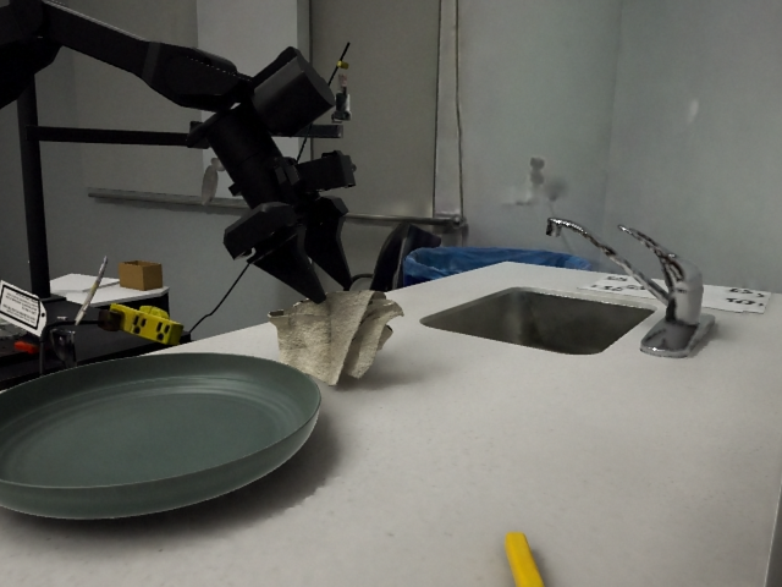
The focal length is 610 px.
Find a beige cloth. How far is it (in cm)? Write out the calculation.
Pixel: (337, 328)
Edge pixels: (329, 292), (352, 376)
Size in the image = √((352 - 329)² + (376 - 292)²) = 87 px
True size ≈ 9.1 cm
Distance from the camera = focal length · true size / size in the image = 610 · 9.1 / 87 = 63.8 cm
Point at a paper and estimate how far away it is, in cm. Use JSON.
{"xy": [743, 301], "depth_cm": 106.1}
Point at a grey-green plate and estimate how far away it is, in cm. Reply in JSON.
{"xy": [99, 444], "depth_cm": 45.8}
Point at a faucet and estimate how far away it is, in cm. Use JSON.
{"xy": [672, 346], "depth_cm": 73.9}
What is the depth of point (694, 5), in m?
1.468
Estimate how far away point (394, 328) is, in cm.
83.0
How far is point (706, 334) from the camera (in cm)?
84.5
